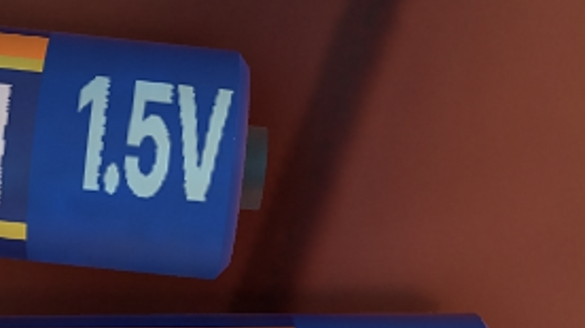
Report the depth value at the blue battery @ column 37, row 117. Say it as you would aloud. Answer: Three inches
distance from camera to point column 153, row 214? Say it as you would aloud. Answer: Three inches
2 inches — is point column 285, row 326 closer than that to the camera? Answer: No
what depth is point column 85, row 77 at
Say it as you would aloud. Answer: Three inches
